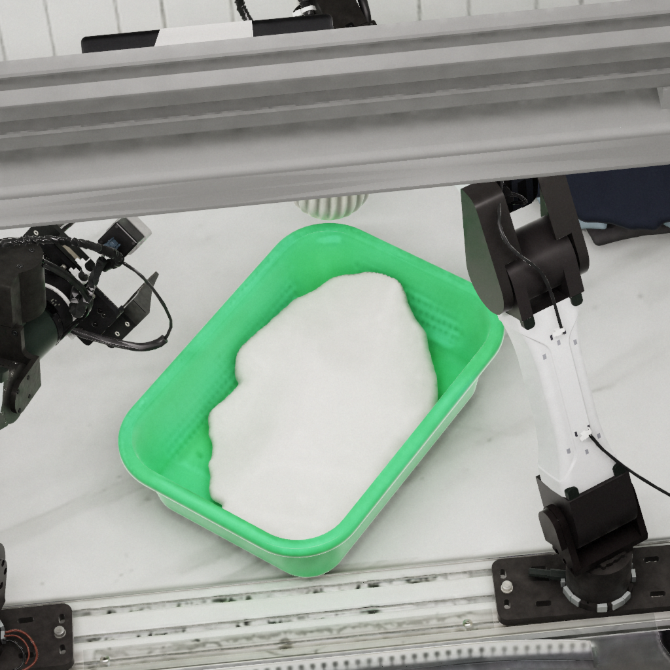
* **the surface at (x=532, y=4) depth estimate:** 2.97m
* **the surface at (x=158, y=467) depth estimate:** 2.58m
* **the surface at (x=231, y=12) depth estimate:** 2.94m
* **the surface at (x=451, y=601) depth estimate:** 2.50m
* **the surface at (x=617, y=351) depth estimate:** 2.67m
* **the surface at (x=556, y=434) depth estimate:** 2.35m
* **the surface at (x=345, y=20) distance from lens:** 2.44m
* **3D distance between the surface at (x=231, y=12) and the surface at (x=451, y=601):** 0.80m
